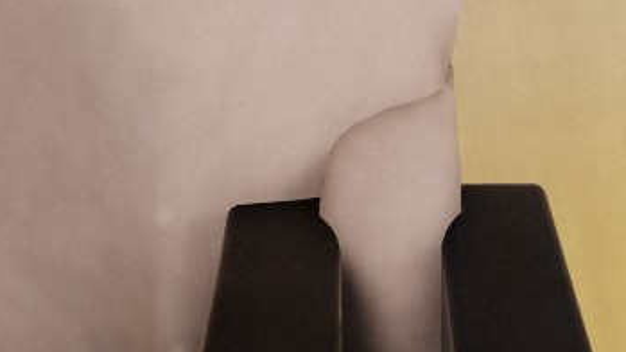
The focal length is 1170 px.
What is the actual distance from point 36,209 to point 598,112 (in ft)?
0.68

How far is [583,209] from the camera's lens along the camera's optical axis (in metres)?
0.28

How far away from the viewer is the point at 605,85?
26.9cm

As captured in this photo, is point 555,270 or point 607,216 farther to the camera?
point 607,216

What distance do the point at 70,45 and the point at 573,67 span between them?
0.21 metres

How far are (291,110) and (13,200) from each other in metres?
0.03

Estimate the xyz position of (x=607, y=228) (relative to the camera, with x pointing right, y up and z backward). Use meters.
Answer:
(0.073, -0.013, -0.286)

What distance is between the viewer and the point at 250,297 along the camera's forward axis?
6.4 centimetres

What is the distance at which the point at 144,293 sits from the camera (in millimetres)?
77

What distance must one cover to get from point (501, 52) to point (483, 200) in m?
0.20

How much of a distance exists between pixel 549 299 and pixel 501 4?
0.662ft

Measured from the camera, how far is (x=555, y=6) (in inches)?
10.23

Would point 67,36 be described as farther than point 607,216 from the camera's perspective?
No

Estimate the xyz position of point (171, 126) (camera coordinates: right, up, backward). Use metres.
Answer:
(-0.009, 0.003, -0.071)

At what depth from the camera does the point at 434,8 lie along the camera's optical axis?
7.0 centimetres

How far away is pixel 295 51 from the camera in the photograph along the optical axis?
0.07 meters

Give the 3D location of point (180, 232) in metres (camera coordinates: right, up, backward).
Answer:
(-0.008, -0.004, -0.074)

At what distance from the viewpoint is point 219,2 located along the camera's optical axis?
0.224ft

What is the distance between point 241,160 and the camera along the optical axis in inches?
2.83

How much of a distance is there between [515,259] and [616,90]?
0.700 ft
